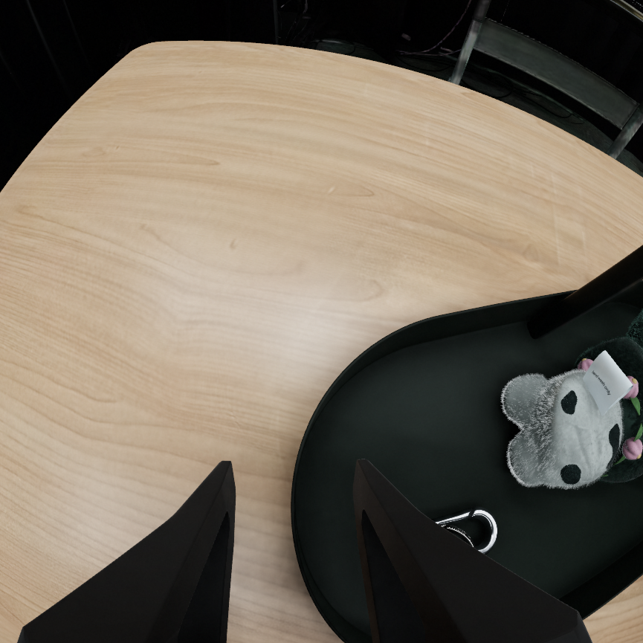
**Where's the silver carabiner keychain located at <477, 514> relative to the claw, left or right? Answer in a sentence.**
Horizontally, the silver carabiner keychain located at <477, 514> is offset from the gripper to the right.

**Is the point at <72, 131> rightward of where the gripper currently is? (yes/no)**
No

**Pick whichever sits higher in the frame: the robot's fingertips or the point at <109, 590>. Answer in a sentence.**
In the frame, the robot's fingertips appear higher than the point at <109, 590>.

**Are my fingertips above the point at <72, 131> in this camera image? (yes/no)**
No.

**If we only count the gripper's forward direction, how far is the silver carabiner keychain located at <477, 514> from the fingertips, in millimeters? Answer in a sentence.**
The forward offset of the silver carabiner keychain located at <477, 514> from the gripper's fingertips along the gripper's pointing direction is 11 millimeters.

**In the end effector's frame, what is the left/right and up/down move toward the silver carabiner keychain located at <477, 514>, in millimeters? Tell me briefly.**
It's 78 millimeters to the right and 46 millimeters down.

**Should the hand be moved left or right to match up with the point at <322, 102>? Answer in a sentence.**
The side of the gripper that the point at <322, 102> is on is the right.

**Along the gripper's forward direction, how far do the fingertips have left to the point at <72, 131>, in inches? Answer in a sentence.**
The forward offset of the point at <72, 131> from the gripper's fingertips along the gripper's pointing direction is 8.3 inches.

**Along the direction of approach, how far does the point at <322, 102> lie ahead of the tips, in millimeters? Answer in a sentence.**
The forward offset of the point at <322, 102> from the gripper's fingertips along the gripper's pointing direction is 212 millimeters.

